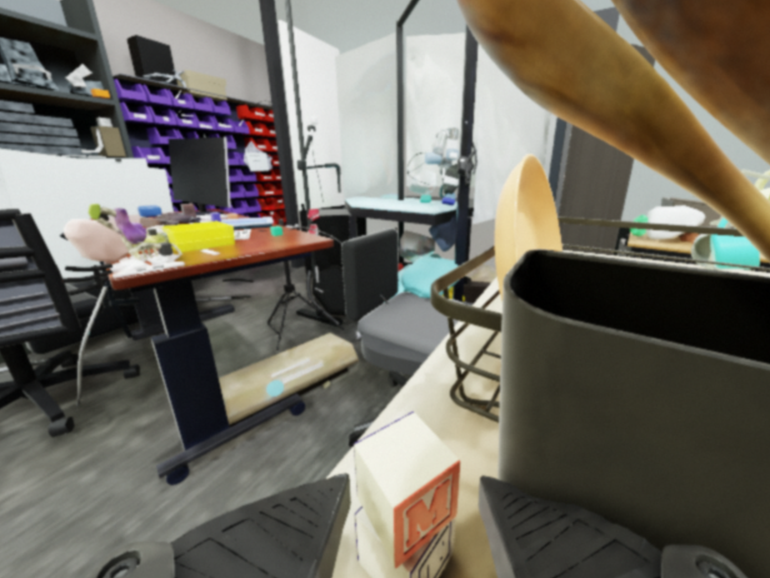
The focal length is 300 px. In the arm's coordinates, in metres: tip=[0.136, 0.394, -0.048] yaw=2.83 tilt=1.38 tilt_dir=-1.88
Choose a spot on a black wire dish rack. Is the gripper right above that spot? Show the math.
Black wire dish rack: at (471, 318)
Going straight down, the gripper lands at: (414, 519)
Error right in the image: about 0.028 m
Error up in the image: about 0.051 m
Image right, in the arm's axes = (cos(yaw), sin(yaw)) = (cos(2.83), sin(2.83)) = (-0.952, 0.307)
Image up, in the arm's axes = (-sin(yaw), cos(yaw)) = (-0.307, -0.952)
Move = error right * image right + error up * image up = 0.028 * (-0.952, 0.307) + 0.051 * (-0.307, -0.952) = (-0.042, -0.040) m
Target = tip + move = (0.136, 0.394) + (-0.042, -0.040) = (0.094, 0.354) m
Distance to move = sqrt((-0.042)^2 + (-0.040)^2) = 0.058 m
Lined up (within 0.02 m)? 0.058 >= 0.02, so no
